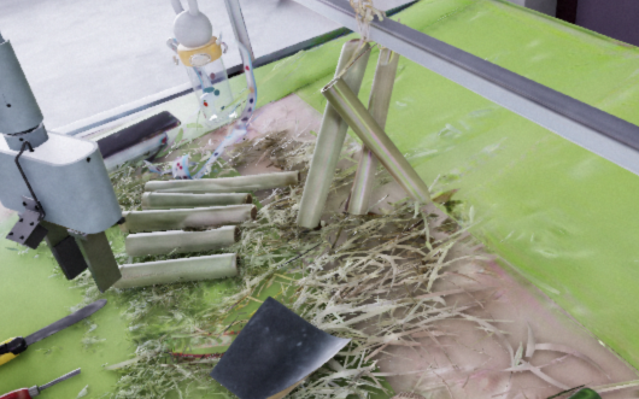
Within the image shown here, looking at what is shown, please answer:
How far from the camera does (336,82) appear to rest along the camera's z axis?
2.418 feet

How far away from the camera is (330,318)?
0.69 metres

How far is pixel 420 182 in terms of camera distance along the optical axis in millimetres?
802

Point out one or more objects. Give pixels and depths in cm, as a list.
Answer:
- clear water bottle (205, 48): 106.3 cm
- pale green bamboo tube (193, 244): 83.4 cm
- black rectangular slab (148, 128): 113.0 cm

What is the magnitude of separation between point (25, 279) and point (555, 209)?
0.80 meters

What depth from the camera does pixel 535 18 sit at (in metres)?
1.31

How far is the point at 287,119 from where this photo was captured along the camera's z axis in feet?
3.73

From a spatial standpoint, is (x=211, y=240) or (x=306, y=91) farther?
(x=306, y=91)

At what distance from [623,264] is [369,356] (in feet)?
1.14

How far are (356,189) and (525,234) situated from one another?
250 millimetres

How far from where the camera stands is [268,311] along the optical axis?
672mm

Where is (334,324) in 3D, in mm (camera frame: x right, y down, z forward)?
(19, 152, 668)

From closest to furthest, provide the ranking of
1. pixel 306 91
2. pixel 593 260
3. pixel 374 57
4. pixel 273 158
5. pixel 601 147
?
pixel 601 147
pixel 593 260
pixel 273 158
pixel 306 91
pixel 374 57

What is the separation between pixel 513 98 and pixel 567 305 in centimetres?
27.8

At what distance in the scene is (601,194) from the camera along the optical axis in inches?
30.62

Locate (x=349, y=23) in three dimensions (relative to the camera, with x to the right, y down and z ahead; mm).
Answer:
(43, -249, 777)

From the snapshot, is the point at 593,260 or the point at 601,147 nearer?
the point at 601,147

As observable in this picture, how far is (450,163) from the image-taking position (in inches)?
35.78
